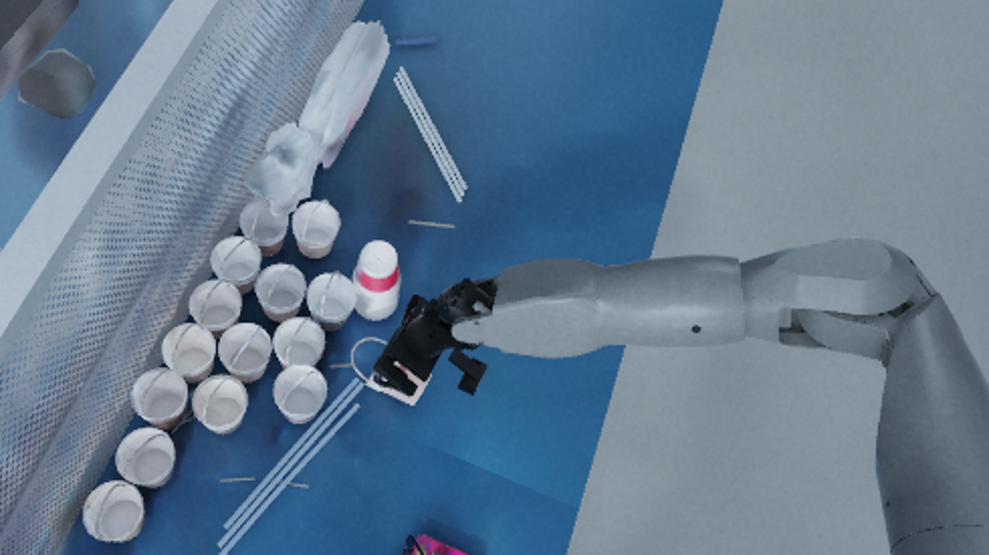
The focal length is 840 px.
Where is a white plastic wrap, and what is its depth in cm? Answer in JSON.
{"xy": [299, 148], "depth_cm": 130.7}
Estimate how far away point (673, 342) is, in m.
0.94
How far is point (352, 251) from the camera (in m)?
1.38
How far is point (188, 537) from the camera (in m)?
1.14
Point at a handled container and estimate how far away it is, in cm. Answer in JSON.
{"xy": [216, 404], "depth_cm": 122.5}
